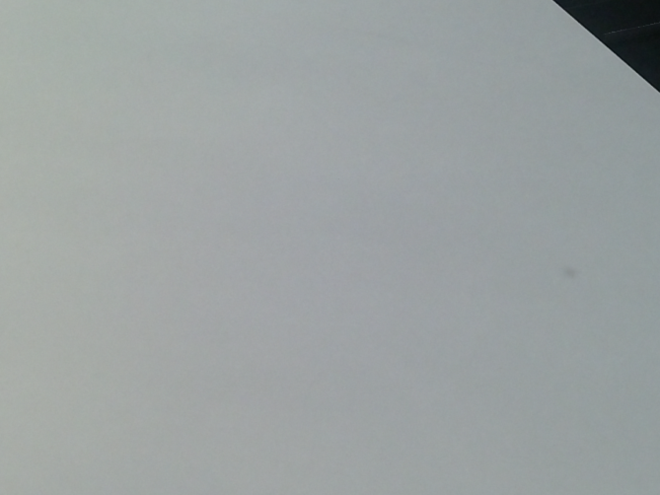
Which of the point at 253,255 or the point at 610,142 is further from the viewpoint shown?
the point at 610,142

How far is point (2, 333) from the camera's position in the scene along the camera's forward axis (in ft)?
0.868

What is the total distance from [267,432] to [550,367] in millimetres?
84

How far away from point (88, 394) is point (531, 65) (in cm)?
23.0

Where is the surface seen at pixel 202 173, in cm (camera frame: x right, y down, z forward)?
(-4.8, -2.8, 32.0)

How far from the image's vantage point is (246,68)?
0.372m

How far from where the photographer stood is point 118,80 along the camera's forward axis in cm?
36.9

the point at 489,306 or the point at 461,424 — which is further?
the point at 489,306

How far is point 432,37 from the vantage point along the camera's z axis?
385 mm

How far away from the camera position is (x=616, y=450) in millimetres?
227

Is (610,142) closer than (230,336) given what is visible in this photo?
No

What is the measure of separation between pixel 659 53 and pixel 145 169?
0.939m

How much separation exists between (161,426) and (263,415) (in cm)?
2.9

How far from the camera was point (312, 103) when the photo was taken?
1.151 feet

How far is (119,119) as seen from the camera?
0.347 metres

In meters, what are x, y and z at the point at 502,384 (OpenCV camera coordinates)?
(0.049, 0.039, 0.244)

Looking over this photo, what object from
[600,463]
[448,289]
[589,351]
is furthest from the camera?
[448,289]

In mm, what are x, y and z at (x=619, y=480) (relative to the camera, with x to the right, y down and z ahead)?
(75, 60, 220)

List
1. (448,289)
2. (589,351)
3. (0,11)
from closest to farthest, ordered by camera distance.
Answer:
(589,351) < (448,289) < (0,11)

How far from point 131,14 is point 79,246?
163 mm

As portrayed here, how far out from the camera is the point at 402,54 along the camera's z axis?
1.232ft

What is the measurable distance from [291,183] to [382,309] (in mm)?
70

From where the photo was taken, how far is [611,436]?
230mm
